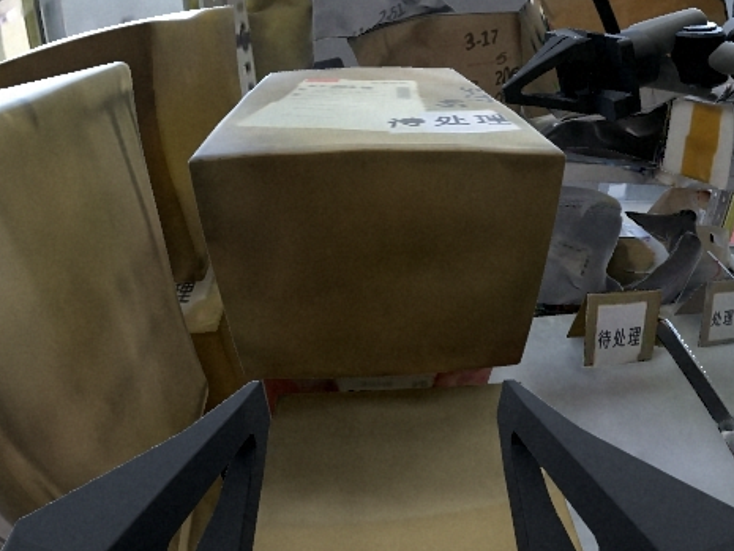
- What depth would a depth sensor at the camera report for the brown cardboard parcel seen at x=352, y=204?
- About 152 mm
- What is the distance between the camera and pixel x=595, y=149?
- About 480 mm
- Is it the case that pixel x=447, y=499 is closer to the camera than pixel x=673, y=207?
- Yes
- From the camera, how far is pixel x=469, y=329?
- About 191 mm
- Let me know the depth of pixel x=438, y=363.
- About 202 mm
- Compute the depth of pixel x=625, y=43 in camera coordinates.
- About 253 mm
